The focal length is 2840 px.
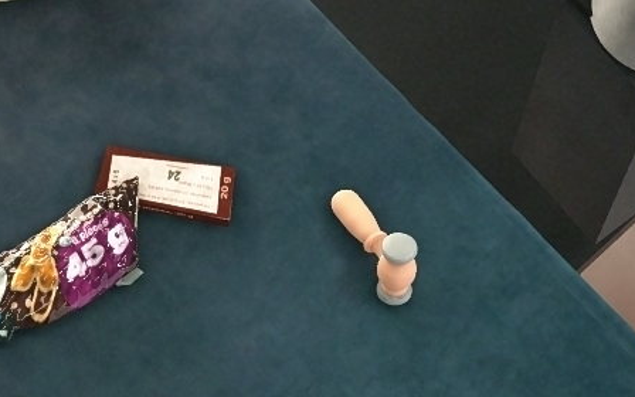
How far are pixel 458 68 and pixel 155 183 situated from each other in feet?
2.594

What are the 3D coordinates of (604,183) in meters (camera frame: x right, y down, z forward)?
(0.299, -0.015, 2.959)

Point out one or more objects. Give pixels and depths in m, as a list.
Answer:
- toy hammer (394, 272): 2.603 m

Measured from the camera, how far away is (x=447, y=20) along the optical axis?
3.392m

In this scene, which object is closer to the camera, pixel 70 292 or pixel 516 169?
pixel 70 292

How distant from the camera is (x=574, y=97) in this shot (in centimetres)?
288.9

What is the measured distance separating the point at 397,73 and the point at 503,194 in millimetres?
196

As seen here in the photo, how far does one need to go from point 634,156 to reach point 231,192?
448 mm

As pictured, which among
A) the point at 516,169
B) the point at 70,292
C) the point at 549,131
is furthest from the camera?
the point at 516,169

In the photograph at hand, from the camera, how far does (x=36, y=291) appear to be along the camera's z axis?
260.3cm

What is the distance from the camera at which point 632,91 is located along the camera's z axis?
2767 millimetres

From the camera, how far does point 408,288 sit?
2.641 meters

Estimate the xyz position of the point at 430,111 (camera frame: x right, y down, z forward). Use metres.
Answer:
(0.133, -0.103, 3.345)

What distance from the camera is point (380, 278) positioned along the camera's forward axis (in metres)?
2.616

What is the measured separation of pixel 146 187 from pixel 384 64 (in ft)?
2.499

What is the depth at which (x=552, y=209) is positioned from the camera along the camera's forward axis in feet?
10.853

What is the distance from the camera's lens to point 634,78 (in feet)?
9.049

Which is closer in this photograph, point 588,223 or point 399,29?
point 588,223
